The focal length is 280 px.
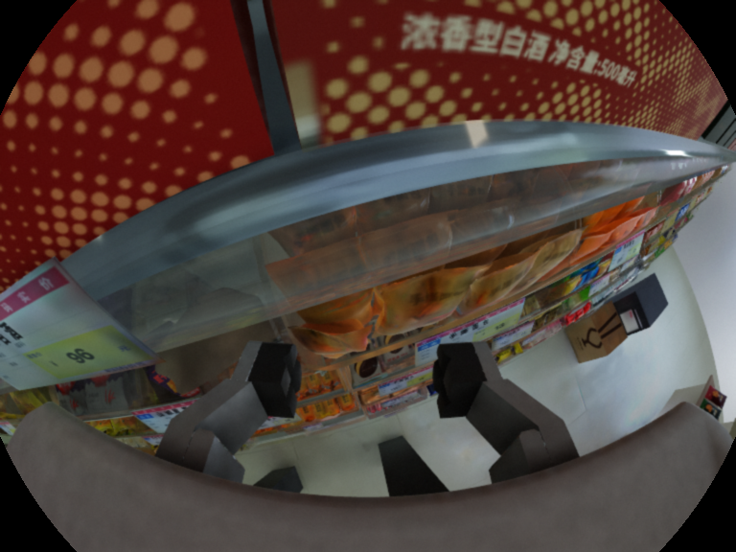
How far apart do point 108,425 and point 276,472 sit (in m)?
1.014

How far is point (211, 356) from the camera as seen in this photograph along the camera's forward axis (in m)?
0.254

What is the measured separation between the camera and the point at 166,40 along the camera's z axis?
19mm

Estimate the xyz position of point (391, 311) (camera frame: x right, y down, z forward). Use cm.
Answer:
(1.5, 2.2, 17.0)

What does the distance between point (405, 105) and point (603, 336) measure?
185.2cm

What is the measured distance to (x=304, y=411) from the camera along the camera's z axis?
69.4 cm

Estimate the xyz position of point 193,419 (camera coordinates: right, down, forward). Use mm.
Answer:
(-41, 34, 50)

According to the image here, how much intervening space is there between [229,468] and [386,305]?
0.129 m

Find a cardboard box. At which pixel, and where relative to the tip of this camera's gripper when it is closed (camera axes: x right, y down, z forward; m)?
[582,335], offset (1.350, 0.352, 1.266)

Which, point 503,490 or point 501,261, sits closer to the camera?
point 503,490

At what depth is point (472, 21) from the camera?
1.08 inches

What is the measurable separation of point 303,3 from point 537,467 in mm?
86

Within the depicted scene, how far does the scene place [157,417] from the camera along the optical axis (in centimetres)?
16.2

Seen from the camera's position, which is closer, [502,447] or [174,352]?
[502,447]

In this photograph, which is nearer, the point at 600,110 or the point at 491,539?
the point at 491,539

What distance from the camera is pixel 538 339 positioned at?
3.339 ft

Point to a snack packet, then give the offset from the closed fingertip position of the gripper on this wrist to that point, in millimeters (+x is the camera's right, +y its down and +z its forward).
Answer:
(338,332), offset (-17, 7, 72)

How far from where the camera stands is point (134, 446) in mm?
594

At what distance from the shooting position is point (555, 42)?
0.101ft
